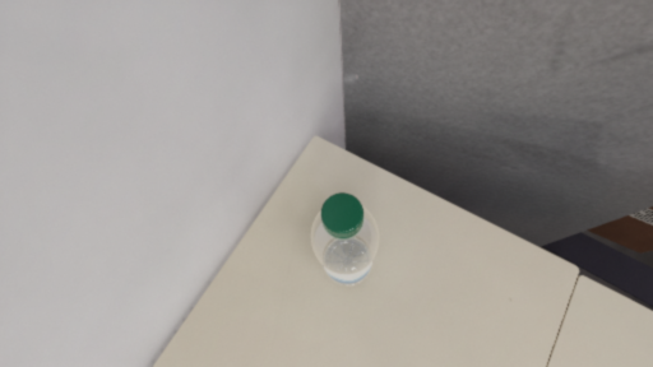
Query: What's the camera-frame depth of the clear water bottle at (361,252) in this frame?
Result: 26.2cm.
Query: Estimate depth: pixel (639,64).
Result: 34.8cm.
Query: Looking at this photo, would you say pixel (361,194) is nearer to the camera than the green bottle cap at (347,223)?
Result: No.
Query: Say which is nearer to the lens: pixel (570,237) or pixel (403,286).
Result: Pixel (403,286).
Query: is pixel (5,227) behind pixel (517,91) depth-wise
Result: No.
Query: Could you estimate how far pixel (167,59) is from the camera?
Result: 22.1cm.
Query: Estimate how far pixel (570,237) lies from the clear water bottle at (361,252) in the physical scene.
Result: 122.4cm.
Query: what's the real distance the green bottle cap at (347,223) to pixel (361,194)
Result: 24.9cm.
